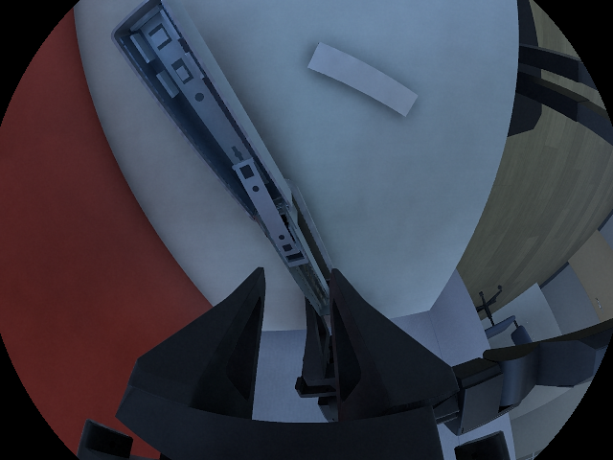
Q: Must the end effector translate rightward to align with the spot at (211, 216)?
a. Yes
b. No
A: b
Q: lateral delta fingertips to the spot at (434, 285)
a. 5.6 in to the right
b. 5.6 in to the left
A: a
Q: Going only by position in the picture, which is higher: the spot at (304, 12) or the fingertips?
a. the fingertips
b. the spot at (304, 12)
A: b
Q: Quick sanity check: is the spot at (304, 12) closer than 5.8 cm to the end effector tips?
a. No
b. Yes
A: a
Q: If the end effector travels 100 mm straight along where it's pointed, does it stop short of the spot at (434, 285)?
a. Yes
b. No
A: b
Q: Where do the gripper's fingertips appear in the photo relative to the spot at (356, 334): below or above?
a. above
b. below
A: a
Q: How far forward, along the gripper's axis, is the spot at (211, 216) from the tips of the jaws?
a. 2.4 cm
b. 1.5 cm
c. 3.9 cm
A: c
